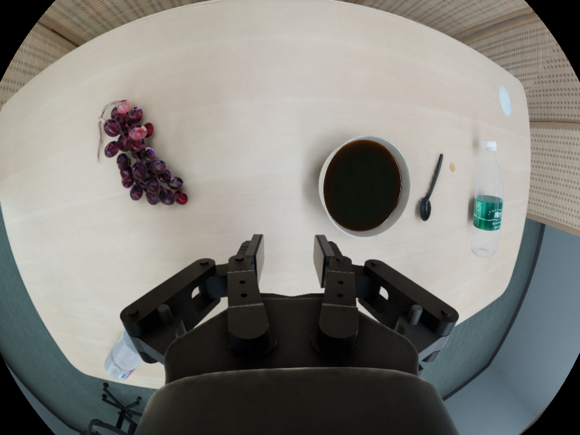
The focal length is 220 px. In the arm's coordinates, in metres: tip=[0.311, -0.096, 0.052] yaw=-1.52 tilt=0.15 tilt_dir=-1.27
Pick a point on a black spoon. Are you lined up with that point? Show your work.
Black spoon: pixel (423, 210)
Spot straight below the gripper: (272, 210)
Gap right in the image ≈ 0.242 m
Gap up in the image ≈ -0.002 m
Image right, in the arm's axes = (cos(yaw), sin(yaw)) = (cos(-1.52), sin(-1.52)) = (0.051, -0.999)
Image up, in the arm's axes = (-sin(yaw), cos(yaw)) = (0.999, 0.051)
Move = gap right * image right + gap up * image up = 0.242 * (0.051, -0.999) + (-0.002) * (0.999, 0.051) = (0.010, -0.242) m
Target = tip + move = (0.311, -0.096) + (0.010, -0.242) = (0.321, -0.338) m
Length of the move = sqrt(0.010^2 + (-0.242)^2) = 0.242 m
Lined up (within 0.02 m)? 0.242 >= 0.02, so no
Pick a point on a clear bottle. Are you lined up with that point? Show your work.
Clear bottle: pixel (486, 225)
Spot straight below the gripper: (272, 210)
Gap right in the image ≈ 0.388 m
Gap up in the image ≈ -0.021 m
Image right, in the arm's axes = (cos(yaw), sin(yaw)) = (cos(-1.52), sin(-1.52)) = (0.051, -0.999)
Image up, in the arm's axes = (-sin(yaw), cos(yaw)) = (0.999, 0.051)
Move = gap right * image right + gap up * image up = 0.388 * (0.051, -0.999) + (-0.021) * (0.999, 0.051) = (-0.001, -0.389) m
Target = tip + move = (0.311, -0.096) + (-0.001, -0.389) = (0.310, -0.485) m
Length of the move = sqrt((-0.001)^2 + (-0.389)^2) = 0.389 m
Lined up (within 0.02 m)? 0.389 >= 0.02, so no
